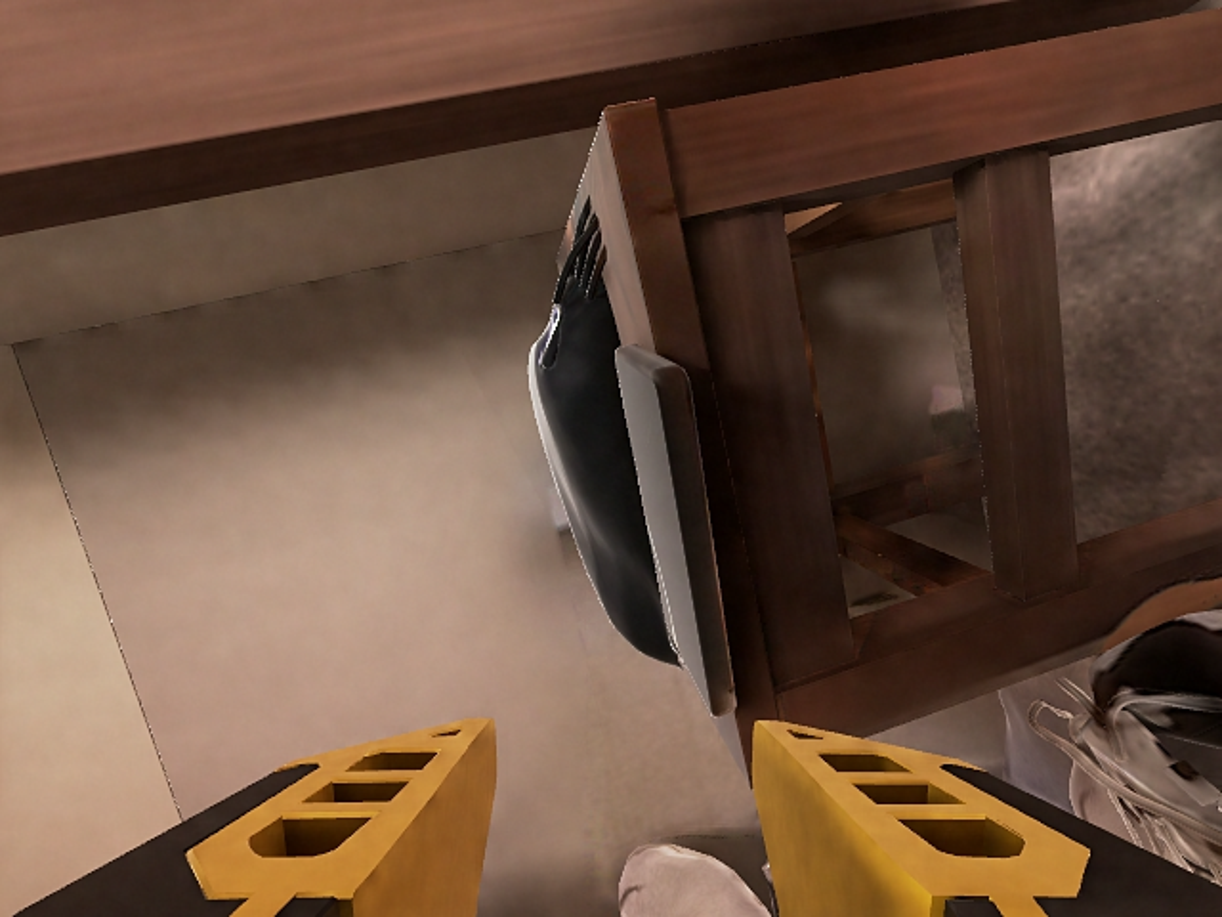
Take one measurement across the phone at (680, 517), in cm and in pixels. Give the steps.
Physical size ≈ 17.1 cm
Edges: (648, 349), (719, 716)
Size in the image = sqrt((719 - 648)^2 + (716 - 349)^2) = 374 px
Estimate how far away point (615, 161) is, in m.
0.213
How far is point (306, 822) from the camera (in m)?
0.061
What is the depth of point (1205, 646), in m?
0.240
